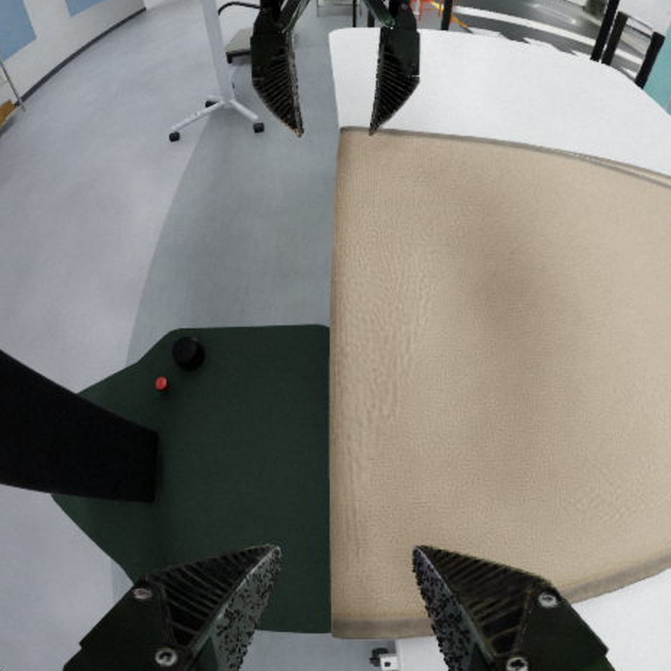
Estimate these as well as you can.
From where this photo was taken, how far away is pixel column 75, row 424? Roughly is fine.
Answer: 39 cm
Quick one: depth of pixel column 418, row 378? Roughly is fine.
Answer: 16 cm
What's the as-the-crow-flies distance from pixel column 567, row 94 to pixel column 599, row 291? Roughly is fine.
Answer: 34 cm
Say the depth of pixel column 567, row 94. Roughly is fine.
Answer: 31 cm
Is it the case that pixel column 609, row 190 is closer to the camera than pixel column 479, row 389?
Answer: no
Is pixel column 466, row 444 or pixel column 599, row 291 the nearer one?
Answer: pixel column 466, row 444
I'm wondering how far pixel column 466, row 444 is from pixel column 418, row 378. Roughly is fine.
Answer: 4 cm
